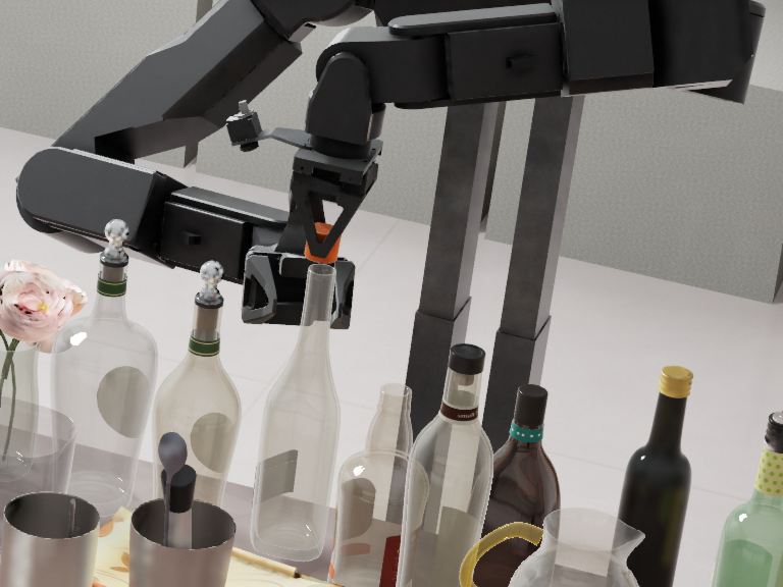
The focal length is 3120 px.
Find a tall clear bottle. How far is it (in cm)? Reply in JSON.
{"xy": [289, 443], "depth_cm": 299.1}
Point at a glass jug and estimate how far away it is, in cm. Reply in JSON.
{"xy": [607, 546], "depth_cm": 284.1}
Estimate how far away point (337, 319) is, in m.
3.006
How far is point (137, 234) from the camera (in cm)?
322.7
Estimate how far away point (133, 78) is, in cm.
329.7
